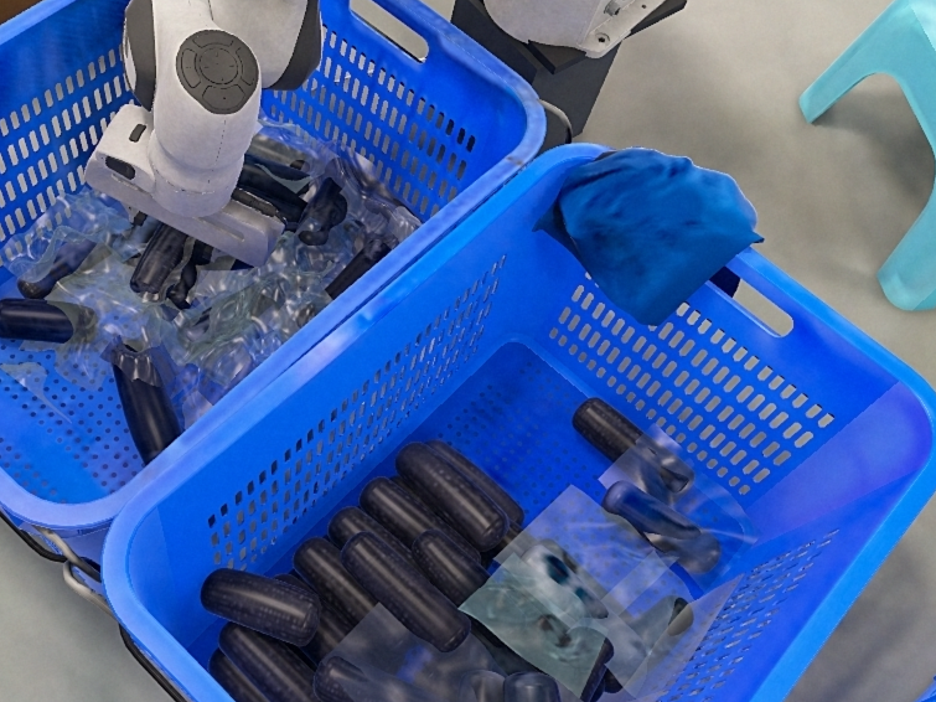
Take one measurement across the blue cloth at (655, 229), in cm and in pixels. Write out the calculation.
Actual span ≈ 13.9 cm
Endpoints: (601, 291), (709, 169)
Span in pixels = √((709 - 601)² + (291 - 169)²) = 163 px
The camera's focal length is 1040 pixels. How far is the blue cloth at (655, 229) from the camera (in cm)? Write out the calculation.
Depth = focal length · actual span / span in pixels = 1040 · 13.9 / 163 = 88.7 cm
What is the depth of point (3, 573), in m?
0.996
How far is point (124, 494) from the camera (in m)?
0.736
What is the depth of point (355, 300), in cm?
83.3
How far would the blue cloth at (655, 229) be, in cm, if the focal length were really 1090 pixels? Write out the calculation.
Depth = focal length · actual span / span in pixels = 1090 · 13.9 / 163 = 93.0 cm
